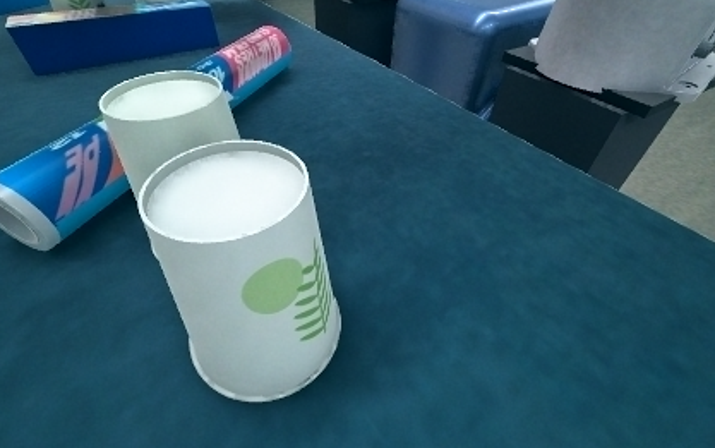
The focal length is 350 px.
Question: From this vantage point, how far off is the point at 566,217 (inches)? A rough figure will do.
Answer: 9in

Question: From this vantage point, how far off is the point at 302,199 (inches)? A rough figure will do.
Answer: 4in

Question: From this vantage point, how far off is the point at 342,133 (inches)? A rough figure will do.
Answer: 12in

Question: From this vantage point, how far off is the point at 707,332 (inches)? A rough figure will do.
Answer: 7in

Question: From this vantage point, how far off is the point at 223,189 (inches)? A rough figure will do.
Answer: 4in

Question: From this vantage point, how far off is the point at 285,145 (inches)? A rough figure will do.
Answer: 11in

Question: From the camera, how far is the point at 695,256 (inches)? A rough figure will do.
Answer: 8in

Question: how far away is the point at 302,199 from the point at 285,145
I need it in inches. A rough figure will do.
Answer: 8in

